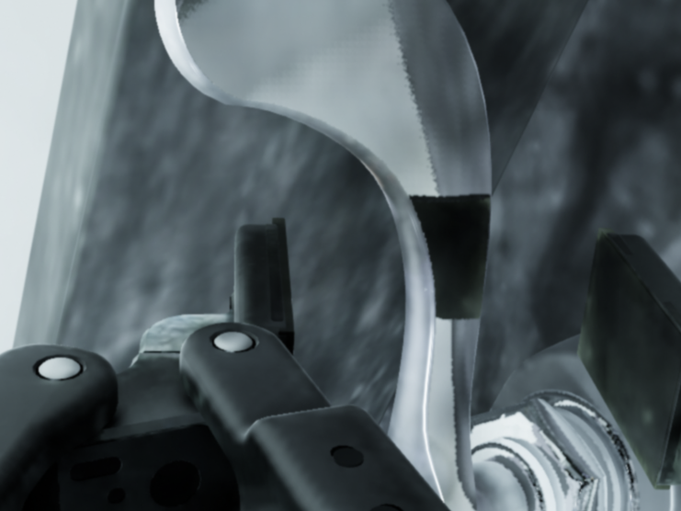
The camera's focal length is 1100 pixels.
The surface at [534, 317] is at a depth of 9.5 inches.
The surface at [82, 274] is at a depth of 7.5 inches.
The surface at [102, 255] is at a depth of 7.5 inches.
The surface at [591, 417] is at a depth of 7.8 inches.
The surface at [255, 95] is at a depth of 5.5 inches.
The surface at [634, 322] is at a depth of 6.1 inches.
